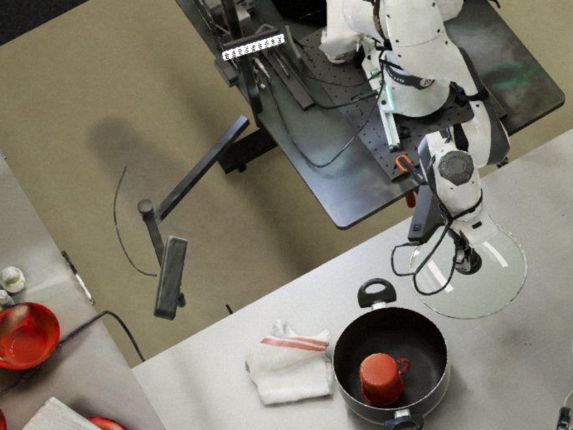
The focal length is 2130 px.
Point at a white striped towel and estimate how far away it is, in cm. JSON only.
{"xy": [294, 378], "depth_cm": 456.0}
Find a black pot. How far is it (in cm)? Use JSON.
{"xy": [357, 337], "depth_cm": 456.6}
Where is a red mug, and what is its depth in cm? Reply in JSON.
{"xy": [385, 388], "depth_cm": 445.3}
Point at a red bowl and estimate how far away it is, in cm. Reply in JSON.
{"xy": [25, 330], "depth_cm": 473.3}
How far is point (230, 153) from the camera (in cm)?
592.3
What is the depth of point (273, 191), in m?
5.93
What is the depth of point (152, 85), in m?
6.19
